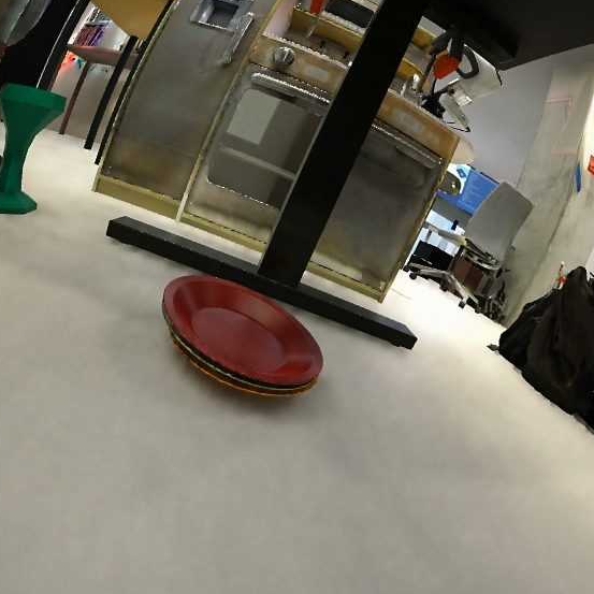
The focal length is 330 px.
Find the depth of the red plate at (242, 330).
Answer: Around 34.5 centimetres
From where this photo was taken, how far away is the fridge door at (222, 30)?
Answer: Around 64.2 centimetres
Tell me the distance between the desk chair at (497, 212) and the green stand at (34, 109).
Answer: Around 274.9 centimetres
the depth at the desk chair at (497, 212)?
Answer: Around 218.4 centimetres
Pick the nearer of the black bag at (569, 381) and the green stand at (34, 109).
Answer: The green stand
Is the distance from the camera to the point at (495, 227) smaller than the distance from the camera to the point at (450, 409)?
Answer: No
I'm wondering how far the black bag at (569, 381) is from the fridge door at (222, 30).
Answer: Around 138.7 centimetres
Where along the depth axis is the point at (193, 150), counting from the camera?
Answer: Around 75.4 centimetres
